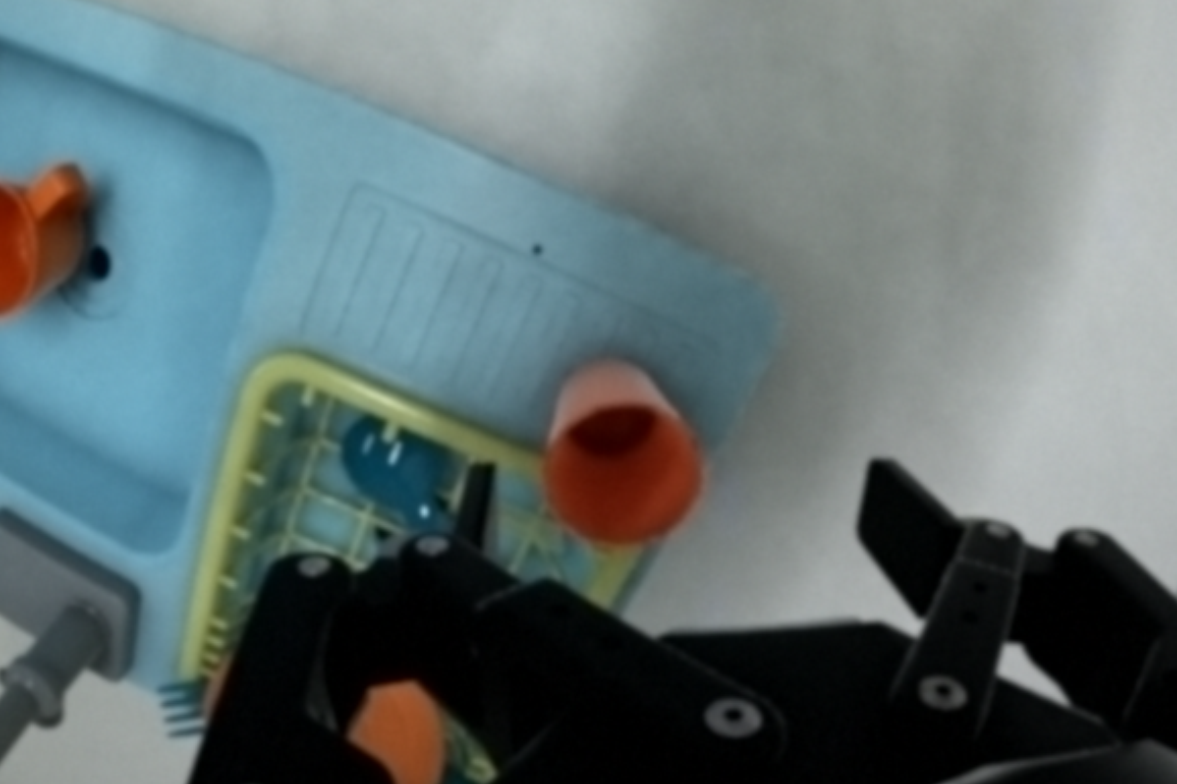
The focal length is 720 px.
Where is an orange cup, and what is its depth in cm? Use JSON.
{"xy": [640, 495], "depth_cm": 20.5}
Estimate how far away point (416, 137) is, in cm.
20.6
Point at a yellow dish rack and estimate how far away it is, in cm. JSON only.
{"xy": [398, 410], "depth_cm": 22.3}
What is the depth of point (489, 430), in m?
0.233
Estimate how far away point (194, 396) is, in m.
0.276
